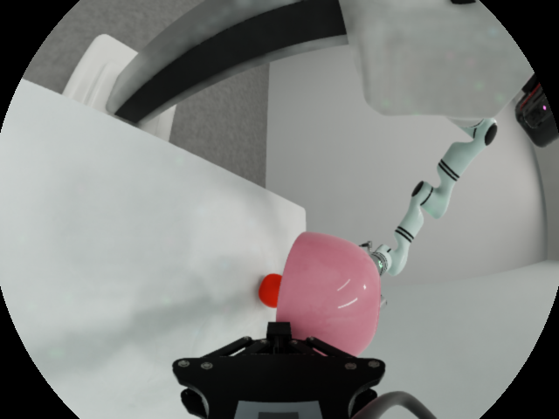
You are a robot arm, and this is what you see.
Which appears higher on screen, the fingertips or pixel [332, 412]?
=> the fingertips
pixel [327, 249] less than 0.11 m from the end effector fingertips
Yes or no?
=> yes
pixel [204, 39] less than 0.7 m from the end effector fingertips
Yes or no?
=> yes
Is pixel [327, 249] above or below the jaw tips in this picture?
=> above
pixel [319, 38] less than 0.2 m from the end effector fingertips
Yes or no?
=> no
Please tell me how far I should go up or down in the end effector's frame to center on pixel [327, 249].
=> 0.058 m up
